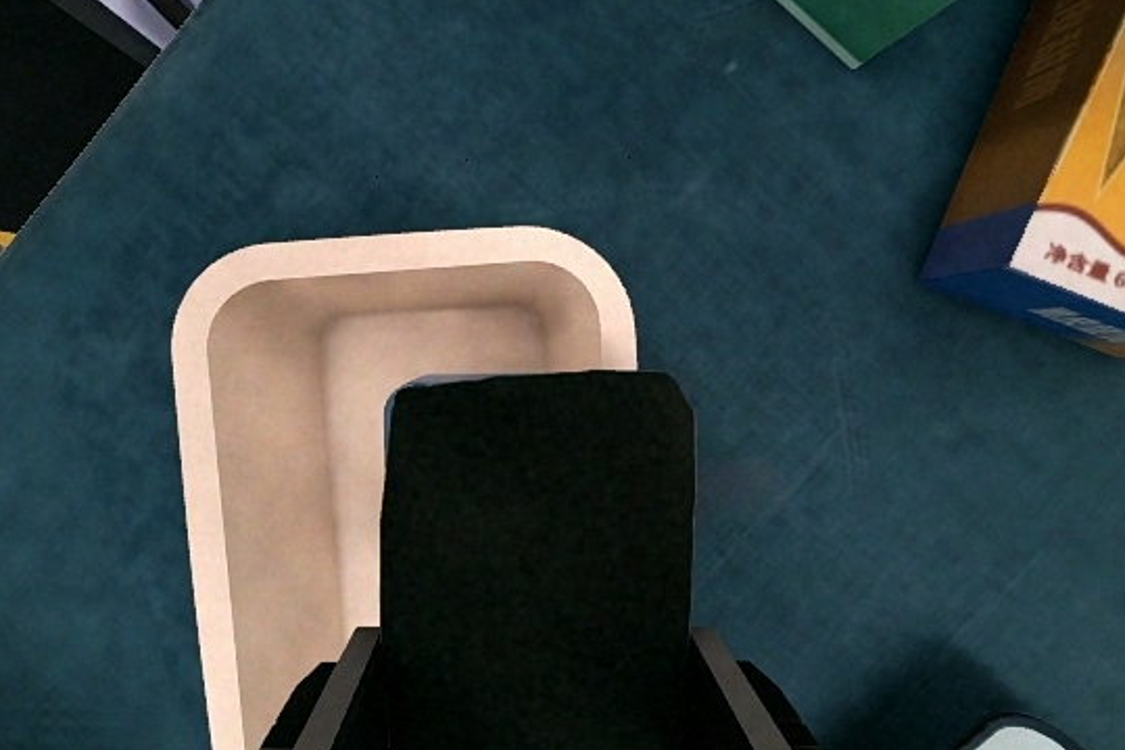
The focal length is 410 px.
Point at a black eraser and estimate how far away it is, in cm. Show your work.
Position in the image: (545, 604)
Edges: (379, 565), (692, 565)
Size in pixels = 692 − 379 = 313 px
Actual size ≈ 5.3 cm
Depth = focal length × actual size ÷ size in pixels = 410 × 5.3 ÷ 313 = 6.9 cm
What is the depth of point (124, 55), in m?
0.240
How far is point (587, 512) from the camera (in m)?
0.068
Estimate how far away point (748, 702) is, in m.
0.061
